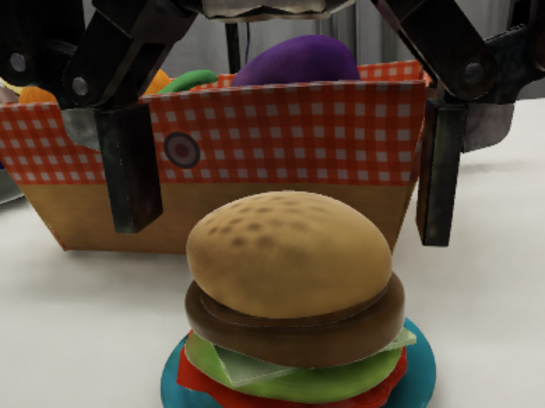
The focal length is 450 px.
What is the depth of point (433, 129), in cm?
11.2
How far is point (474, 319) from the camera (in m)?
0.198
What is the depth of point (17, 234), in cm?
35.6
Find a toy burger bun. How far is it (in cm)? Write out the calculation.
Pixel: (256, 253)
Edges: (187, 255), (391, 255)
Size in the image = 391 - 187 = 204 px
Real size: about 6.0 cm
Distance = focal length * real size / size in the image = 450 * 6.0 / 204 = 13.2 cm
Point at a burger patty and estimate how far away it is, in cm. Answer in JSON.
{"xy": [343, 333], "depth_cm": 12.5}
